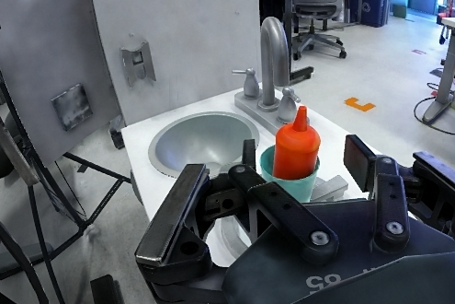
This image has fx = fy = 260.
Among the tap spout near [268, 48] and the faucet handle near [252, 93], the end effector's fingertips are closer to the tap spout.
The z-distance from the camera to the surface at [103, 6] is 31 cm.
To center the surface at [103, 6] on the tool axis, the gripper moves 25 cm left and 13 cm up.
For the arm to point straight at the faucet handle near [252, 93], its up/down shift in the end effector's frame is 3 cm down.
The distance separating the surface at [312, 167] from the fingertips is 4 cm.
